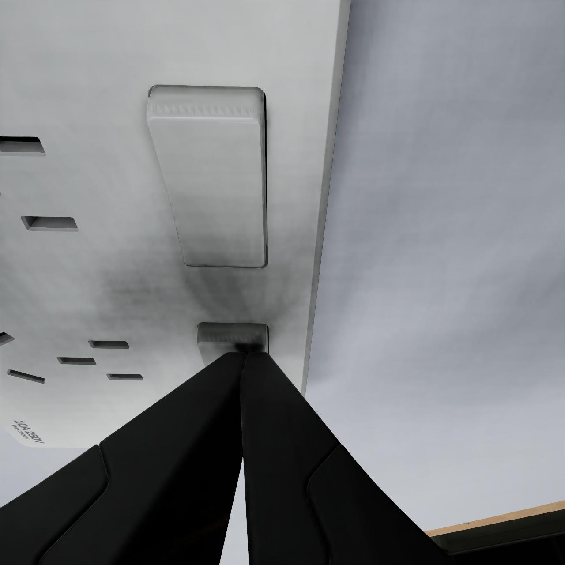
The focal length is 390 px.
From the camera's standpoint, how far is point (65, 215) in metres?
0.060

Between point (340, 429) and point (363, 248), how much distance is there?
10.2 cm

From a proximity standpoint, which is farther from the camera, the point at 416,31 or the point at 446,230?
the point at 446,230

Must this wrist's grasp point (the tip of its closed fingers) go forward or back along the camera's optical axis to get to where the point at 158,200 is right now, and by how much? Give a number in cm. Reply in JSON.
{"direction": "back", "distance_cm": 2.1}

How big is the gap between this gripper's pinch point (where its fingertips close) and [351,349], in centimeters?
5.7

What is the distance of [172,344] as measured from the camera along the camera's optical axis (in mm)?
83

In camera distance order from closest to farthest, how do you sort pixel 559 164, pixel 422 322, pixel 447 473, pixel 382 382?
1. pixel 559 164
2. pixel 422 322
3. pixel 382 382
4. pixel 447 473

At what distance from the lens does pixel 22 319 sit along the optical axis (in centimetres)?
7.8

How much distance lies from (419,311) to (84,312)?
87 millimetres

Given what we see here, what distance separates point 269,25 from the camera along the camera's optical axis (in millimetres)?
42

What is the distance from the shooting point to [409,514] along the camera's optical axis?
0.823 ft

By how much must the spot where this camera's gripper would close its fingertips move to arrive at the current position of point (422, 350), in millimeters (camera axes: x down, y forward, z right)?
(5, 49, 52)

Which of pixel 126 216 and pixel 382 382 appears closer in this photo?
pixel 126 216

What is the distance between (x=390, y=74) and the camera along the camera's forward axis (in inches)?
2.75

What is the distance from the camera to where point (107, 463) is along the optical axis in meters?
0.039

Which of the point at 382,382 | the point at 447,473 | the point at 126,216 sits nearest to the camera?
the point at 126,216

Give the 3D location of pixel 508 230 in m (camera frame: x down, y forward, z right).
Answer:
(-0.012, 0.094, 0.054)

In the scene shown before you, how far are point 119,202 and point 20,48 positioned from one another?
0.069ft

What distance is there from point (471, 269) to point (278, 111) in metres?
0.076

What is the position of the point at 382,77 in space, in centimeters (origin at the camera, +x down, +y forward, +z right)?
(-3.7, 7.0, 1.8)

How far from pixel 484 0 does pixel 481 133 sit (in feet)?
0.075

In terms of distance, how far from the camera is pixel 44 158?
0.054 metres

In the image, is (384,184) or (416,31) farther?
(384,184)

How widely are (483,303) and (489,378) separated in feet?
0.139

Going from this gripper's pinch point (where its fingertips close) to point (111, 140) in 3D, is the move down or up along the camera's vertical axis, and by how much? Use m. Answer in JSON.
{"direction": "up", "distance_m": 0.036}

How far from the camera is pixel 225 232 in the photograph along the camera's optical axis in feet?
0.201

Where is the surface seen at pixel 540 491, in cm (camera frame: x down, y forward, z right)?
(11.6, 21.8, 14.3)
